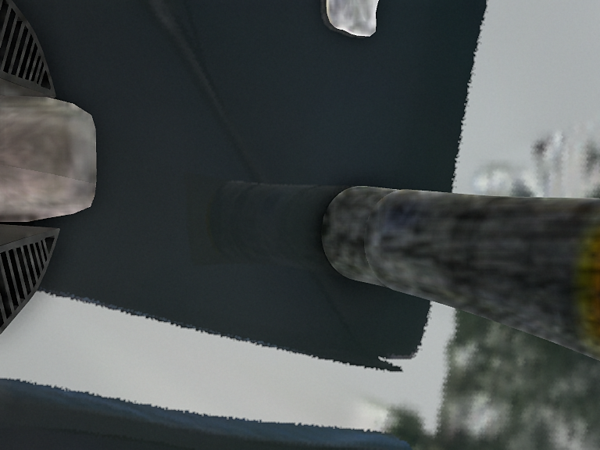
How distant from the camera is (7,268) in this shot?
0.153 metres

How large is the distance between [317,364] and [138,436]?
6.8cm

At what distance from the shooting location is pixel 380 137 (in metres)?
0.254

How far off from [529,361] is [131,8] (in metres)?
0.230

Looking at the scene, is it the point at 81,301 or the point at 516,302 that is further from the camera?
the point at 81,301

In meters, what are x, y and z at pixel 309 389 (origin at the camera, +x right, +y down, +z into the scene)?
(0.004, 0.059, 0.245)

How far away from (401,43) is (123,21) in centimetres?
10.8

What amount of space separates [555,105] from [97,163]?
211 mm

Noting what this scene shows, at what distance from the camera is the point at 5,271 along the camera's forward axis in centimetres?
15.4

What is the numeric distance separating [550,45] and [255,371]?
19.6cm

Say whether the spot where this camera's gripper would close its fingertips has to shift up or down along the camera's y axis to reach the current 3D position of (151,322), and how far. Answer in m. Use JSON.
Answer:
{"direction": "down", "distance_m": 0.047}

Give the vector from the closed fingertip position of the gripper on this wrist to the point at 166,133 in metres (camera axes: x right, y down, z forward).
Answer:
(0.035, -0.011, 0.029)

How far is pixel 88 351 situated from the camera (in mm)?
200

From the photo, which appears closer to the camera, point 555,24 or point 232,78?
point 232,78

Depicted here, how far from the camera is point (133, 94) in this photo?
201 mm

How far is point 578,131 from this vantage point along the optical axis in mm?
319

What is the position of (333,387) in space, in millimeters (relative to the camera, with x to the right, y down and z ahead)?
(13, 60, 251)

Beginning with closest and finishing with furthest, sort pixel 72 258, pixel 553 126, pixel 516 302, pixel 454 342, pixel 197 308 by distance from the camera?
pixel 516 302, pixel 72 258, pixel 197 308, pixel 454 342, pixel 553 126

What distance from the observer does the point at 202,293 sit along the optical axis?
21.8 centimetres

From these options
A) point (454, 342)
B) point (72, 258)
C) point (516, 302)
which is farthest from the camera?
point (454, 342)

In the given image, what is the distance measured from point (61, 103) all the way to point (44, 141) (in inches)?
0.47

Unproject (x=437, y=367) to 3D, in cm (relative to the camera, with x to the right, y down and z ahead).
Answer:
(5.7, 5.9, 28.0)

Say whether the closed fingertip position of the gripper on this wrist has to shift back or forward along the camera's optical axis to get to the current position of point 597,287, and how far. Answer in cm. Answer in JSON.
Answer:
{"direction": "back", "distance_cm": 2.2}

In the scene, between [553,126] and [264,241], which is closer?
[264,241]

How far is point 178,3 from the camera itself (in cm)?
20.6

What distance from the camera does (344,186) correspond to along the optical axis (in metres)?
0.246

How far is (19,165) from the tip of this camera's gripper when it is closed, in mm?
4
